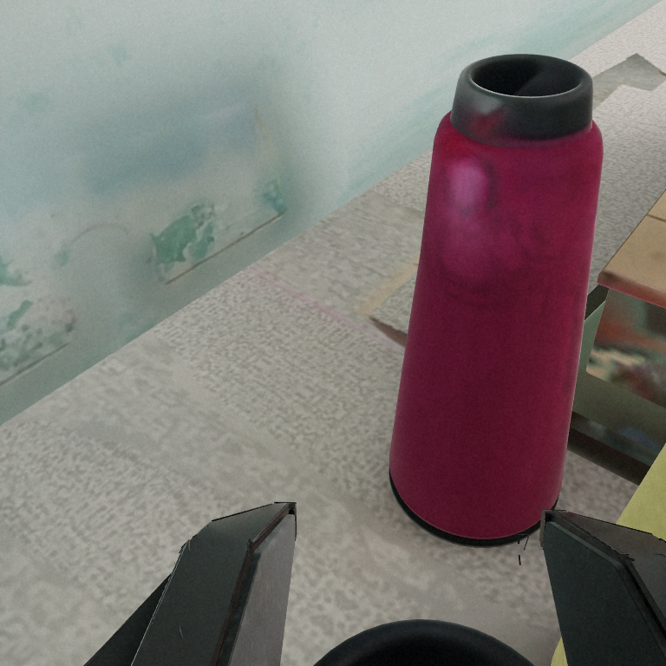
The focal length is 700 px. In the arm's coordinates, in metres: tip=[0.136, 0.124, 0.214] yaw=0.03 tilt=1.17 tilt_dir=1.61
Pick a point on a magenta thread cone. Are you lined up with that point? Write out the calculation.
Magenta thread cone: pixel (484, 379)
Where the gripper would land if it went straight down: below the image
Offset right in the image ≈ 0.027 m
Offset up in the image ≈ 0.100 m
Image right, in the arm's axes = (cos(yaw), sin(yaw)) = (cos(0.03), sin(0.03)) = (1.000, 0.030)
Image up, in the arm's axes = (-sin(yaw), cos(yaw)) = (-0.030, 1.000)
Move = offset right × image right + offset up × image up = 0.027 × (1.000, 0.030) + 0.100 × (-0.030, 1.000) = (0.024, 0.101) m
New position = tip + move = (0.136, 0.124) + (0.024, 0.101) = (0.160, 0.225) m
Distance to move = √(0.024² + 0.101²) = 0.104 m
Lined up (within 0.02 m)? 0.104 ≥ 0.02, so no
